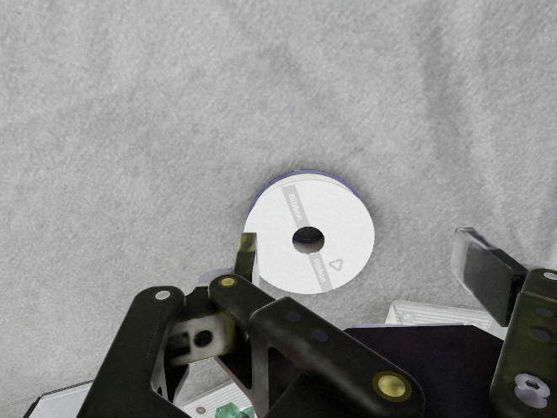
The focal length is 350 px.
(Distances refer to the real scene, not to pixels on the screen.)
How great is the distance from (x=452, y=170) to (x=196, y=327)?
0.189 m

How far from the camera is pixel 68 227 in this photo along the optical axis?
25.0 cm

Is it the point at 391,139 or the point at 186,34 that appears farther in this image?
the point at 391,139

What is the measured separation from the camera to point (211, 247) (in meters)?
0.255

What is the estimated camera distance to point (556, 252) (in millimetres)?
249

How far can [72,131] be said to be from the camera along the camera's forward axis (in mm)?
220

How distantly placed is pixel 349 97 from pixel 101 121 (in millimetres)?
153

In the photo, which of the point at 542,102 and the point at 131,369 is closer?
the point at 131,369

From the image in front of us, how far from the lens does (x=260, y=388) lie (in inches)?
3.79

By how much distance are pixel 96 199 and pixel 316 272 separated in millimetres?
155

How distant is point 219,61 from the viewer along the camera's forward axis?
198 millimetres

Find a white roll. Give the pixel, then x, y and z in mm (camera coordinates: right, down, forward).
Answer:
[278, 263], at (0, 34, 236)

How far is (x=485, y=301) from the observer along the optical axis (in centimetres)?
13.5

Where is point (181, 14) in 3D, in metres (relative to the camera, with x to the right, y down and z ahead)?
(-0.054, -0.109, 0.187)

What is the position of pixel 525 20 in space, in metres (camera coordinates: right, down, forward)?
(0.137, -0.105, 0.183)

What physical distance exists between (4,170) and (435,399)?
27.2 centimetres

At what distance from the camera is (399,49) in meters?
0.192

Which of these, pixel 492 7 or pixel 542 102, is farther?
pixel 542 102
